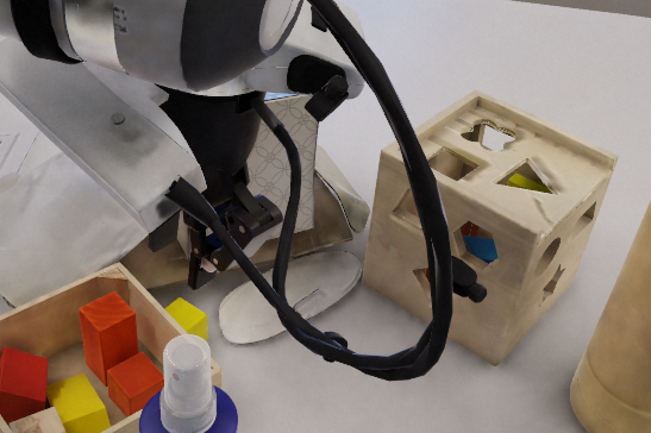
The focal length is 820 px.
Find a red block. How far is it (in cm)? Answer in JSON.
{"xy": [114, 317], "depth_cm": 57.1}
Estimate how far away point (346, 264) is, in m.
0.728
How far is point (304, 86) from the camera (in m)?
0.436
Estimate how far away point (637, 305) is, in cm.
53.9
